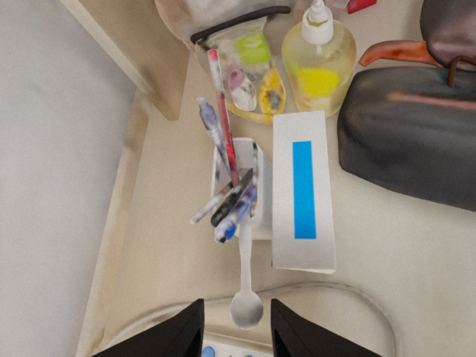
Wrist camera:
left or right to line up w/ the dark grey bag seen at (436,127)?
That's right.

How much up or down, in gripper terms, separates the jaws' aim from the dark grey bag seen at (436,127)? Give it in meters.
That's 0.088m up, gripper frame.

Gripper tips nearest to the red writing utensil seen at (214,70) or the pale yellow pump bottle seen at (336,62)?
The closer one is the red writing utensil.

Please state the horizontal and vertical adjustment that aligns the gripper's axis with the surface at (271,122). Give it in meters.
The sideways and vertical offset from the gripper's axis to the surface at (271,122) is 0.044m right and 0.092m up.

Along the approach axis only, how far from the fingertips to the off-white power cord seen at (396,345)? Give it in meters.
Something like 0.106m.

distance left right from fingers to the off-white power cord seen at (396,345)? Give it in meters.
Maybe 0.146m right.

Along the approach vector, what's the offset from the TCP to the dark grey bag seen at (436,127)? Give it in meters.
Estimated 0.111m.

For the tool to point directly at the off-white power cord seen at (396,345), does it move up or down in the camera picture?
Down, in the camera frame.

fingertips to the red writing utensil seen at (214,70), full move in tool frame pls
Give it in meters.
It's 0.020m left, 0.136m up and 0.133m forward in the gripper's frame.

